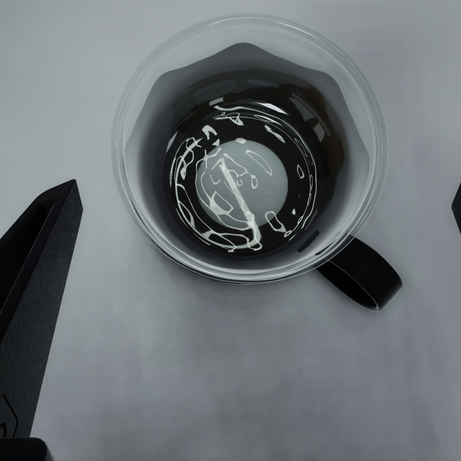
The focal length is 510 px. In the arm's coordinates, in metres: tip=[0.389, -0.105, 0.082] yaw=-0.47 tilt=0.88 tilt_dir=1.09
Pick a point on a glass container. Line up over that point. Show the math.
Glass container: pixel (243, 162)
Spot straight below the gripper: (254, 220)
Error right in the picture: about -0.004 m
Error up in the picture: about 0.021 m
Picture right, in the arm's axes = (cos(yaw), sin(yaw)) = (cos(-0.47), sin(-0.47)) = (0.892, -0.453)
Picture up, in the arm's axes = (-sin(yaw), cos(yaw)) = (0.453, 0.892)
Move = error right * picture right + error up * picture up = -0.004 * (0.892, -0.453) + 0.021 * (0.453, 0.892) = (0.006, 0.021) m
Target = tip + move = (0.389, -0.105) + (0.006, 0.021) = (0.395, -0.084) m
Length of the move = sqrt(0.006^2 + 0.021^2) = 0.022 m
Lined up before the move (within 0.02 m)? 0.022 >= 0.02, so no
